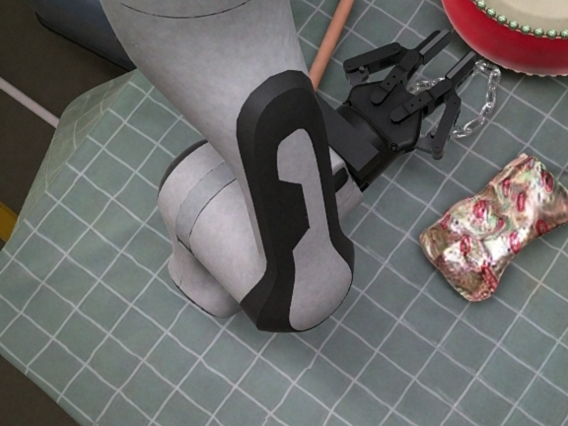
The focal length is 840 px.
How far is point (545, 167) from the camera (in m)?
0.857
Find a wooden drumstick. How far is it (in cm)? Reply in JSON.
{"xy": [332, 38], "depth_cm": 93.4}
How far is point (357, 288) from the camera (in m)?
0.885
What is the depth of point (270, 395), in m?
0.865
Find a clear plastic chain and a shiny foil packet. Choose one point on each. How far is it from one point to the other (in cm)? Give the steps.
Clear plastic chain: pixel (480, 120), depth ≈ 90.4 cm
Shiny foil packet: pixel (529, 192), depth ≈ 84.7 cm
Difference in the image plane ≈ 8.9 cm
Depth difference = 90.4 - 84.7 = 5.7 cm
Distance = √(difference in the image plane² + depth difference²) = √(8.9² + 5.7²) = 10.6 cm
